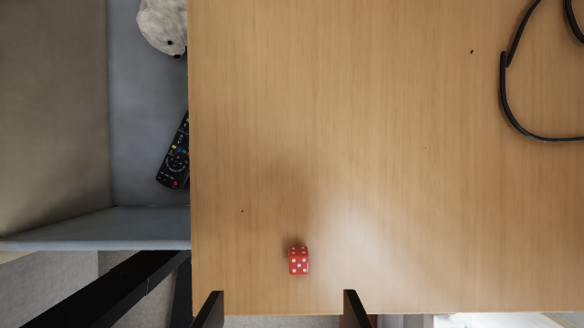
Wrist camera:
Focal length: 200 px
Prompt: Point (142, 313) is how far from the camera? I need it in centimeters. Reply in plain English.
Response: The estimated depth of point (142, 313) from the camera is 90.1 cm.

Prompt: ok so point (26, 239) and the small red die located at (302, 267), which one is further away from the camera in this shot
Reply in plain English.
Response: Between the small red die located at (302, 267) and point (26, 239), the one that lies farther from the camera is point (26, 239).

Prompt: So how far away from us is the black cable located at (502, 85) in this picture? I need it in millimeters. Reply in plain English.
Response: The black cable located at (502, 85) is at a depth of 157 mm.

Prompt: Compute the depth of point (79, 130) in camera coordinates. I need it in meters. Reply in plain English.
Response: In this image, the depth of point (79, 130) is roughly 0.341 m.

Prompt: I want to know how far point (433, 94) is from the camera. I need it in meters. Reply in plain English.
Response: Seen from the camera, point (433, 94) lies at a depth of 0.160 m.

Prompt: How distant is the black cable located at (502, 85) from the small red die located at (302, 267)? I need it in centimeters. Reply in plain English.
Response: The real-world distance between the small red die located at (302, 267) and the black cable located at (502, 85) is approximately 21.5 cm.

